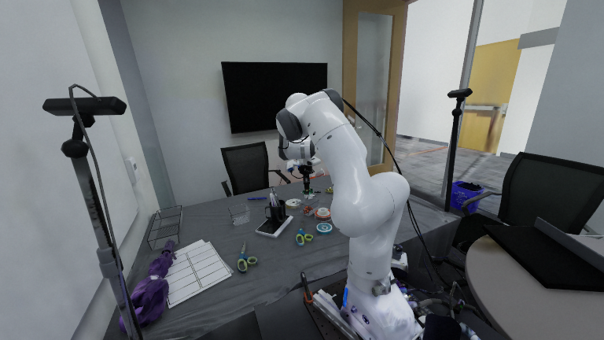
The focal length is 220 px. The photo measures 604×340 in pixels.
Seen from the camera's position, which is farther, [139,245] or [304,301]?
[139,245]

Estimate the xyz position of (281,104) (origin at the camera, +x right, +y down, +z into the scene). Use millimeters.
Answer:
(-245, -772, 2591)

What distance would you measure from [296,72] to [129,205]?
6.963ft

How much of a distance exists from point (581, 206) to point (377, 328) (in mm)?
1516

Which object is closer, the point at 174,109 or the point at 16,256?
the point at 16,256

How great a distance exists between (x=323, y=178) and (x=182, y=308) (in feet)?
4.142

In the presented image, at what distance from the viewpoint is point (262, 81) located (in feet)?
7.947

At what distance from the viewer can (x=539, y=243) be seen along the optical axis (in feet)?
3.075

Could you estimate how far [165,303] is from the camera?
2.425 feet

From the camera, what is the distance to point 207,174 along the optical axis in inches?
101.83

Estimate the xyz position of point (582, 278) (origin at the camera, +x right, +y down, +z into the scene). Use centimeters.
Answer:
(97.0, 37.4, 76.3)

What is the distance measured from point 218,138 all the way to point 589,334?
8.949 ft

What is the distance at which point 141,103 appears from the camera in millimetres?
2147

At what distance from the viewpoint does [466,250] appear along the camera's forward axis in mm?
1332

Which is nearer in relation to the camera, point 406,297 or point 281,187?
point 406,297

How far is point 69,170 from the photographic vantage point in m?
0.646

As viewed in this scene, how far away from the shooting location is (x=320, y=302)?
0.665 m

